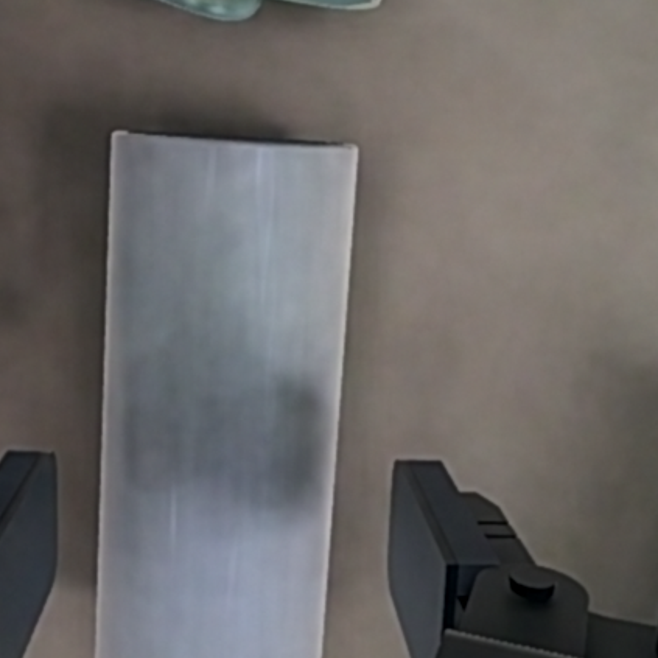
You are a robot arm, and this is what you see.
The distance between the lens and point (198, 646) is 0.167 m.
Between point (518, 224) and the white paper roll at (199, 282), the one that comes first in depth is the white paper roll at (199, 282).
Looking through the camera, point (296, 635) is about 0.176 m away.
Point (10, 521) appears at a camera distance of 0.120 m.
